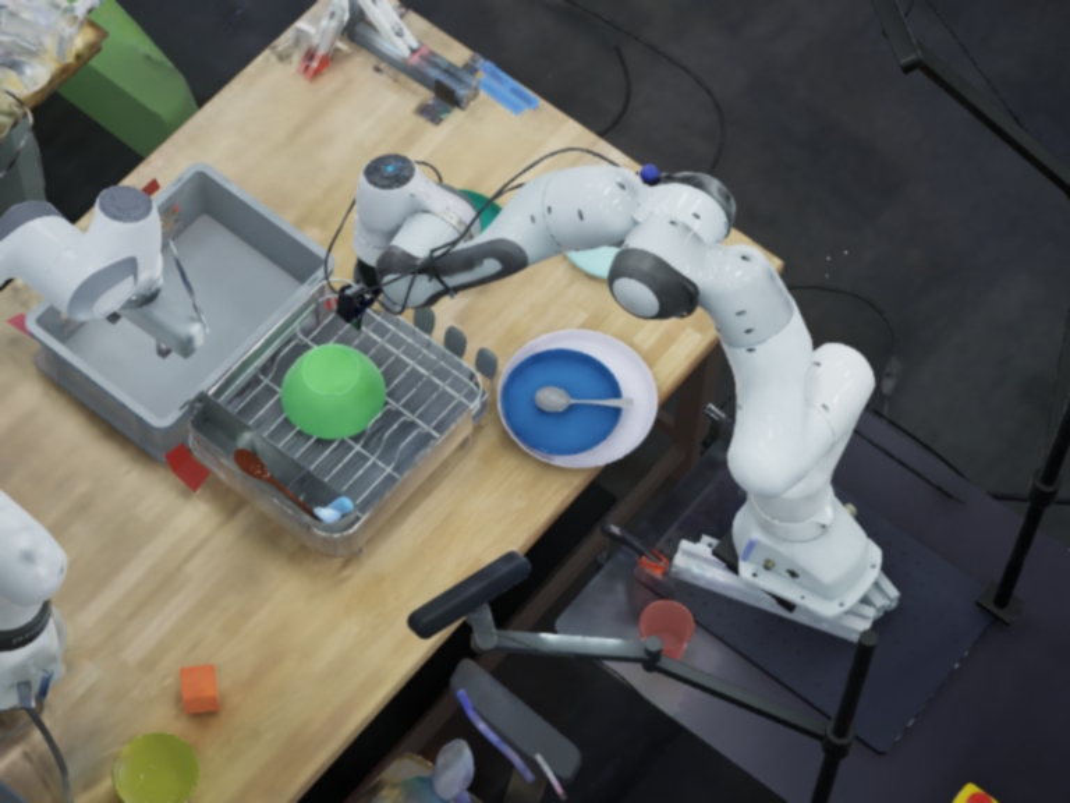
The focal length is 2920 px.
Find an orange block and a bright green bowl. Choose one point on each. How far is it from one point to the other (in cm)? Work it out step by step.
Orange block: pixel (195, 694), depth ≈ 414.9 cm
Bright green bowl: pixel (328, 409), depth ≈ 433.4 cm
Difference in the image plane ≈ 44.1 cm
Depth difference = 433.4 - 414.9 = 18.5 cm
Total distance = √(difference in the image plane² + depth difference²) = √(44.1² + 18.5²) = 47.8 cm
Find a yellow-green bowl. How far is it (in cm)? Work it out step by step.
Location: (138, 768)
Edge pixels: (113, 767), (199, 767)
Size in the image = 199 - 113 = 86 px
True size ≈ 12.0 cm
Depth = focal length · true size / size in the image = 2920 · 12.0 / 86 = 407.4 cm
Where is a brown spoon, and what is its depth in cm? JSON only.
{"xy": [244, 456], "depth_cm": 417.4}
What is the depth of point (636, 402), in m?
4.469
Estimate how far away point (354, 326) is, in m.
4.308
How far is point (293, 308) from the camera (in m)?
4.395
